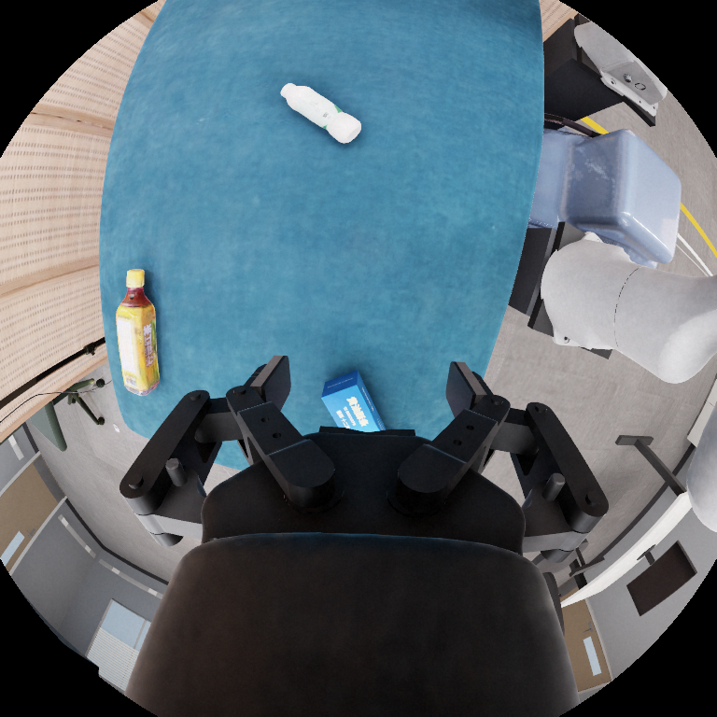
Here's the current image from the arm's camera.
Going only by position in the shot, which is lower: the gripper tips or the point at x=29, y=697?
The point at x=29, y=697 is lower in the shot.
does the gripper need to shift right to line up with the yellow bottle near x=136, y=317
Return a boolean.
False
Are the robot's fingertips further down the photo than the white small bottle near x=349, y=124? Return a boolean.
True.
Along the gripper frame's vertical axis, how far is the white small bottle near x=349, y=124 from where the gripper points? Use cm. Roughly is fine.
It's 22 centimetres up.
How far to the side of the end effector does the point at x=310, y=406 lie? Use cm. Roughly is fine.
Should be 9 centimetres left.
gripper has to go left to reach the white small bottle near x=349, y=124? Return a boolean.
True
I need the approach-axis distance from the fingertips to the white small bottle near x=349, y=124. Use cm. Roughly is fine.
Approx. 20 centimetres.
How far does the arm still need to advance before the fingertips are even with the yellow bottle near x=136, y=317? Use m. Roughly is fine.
0.18 metres ahead.
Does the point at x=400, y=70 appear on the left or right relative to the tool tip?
I'd say right.
